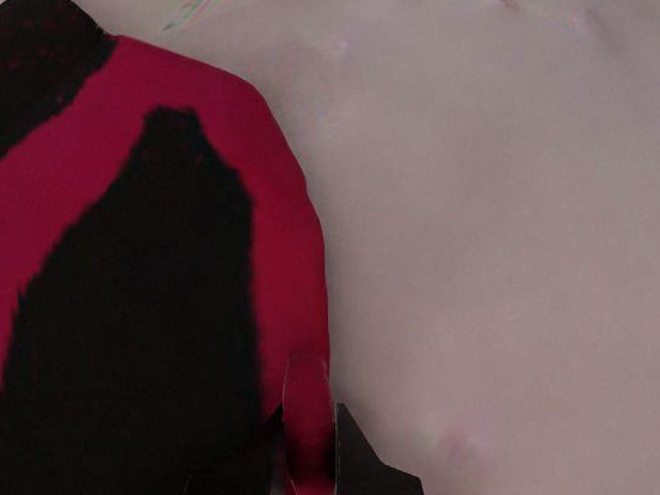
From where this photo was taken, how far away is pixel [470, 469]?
4.2 in.
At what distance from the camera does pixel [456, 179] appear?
5.9 in.
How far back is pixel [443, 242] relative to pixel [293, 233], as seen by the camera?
1.0 in.
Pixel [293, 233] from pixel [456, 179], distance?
2.7 in.
